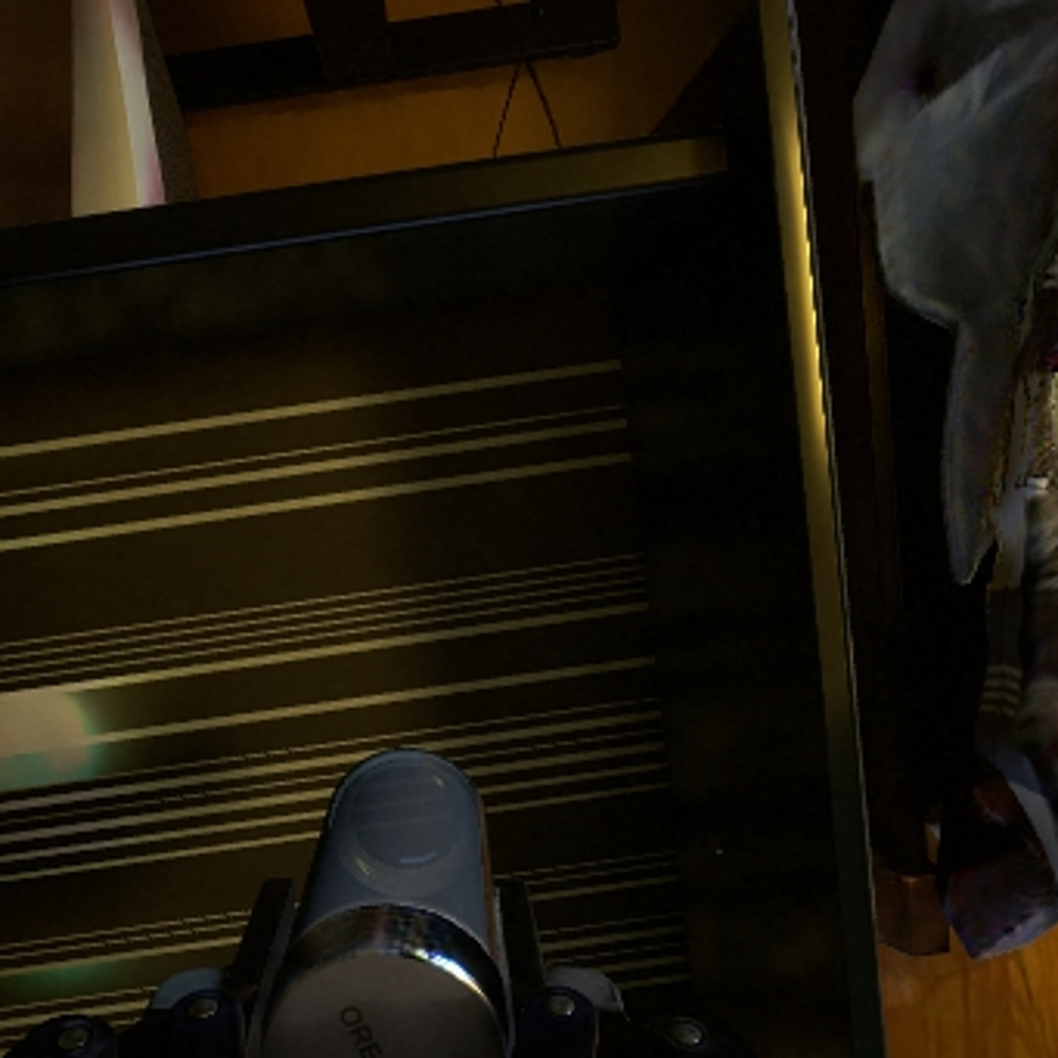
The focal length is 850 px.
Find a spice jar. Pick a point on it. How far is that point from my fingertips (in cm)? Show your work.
Where the fingertips would meet: at (394, 915), depth ≈ 18.2 cm
Spice jar: at (370, 833), depth ≈ 18.3 cm
Ahead = object depth - fingertip depth = 18.3 - 18.2 = 0.1 cm
Right of the fingertips ≈ -0.5 cm
Down from the fingertips ≈ -1.7 cm
Straight-line distance = √(ahead² + right² + down²) = √(0.1² + (-0.5)² + (-1.7)²) = 1.8 cm
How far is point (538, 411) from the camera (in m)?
0.356
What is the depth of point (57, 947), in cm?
37.9
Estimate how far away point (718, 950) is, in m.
0.333
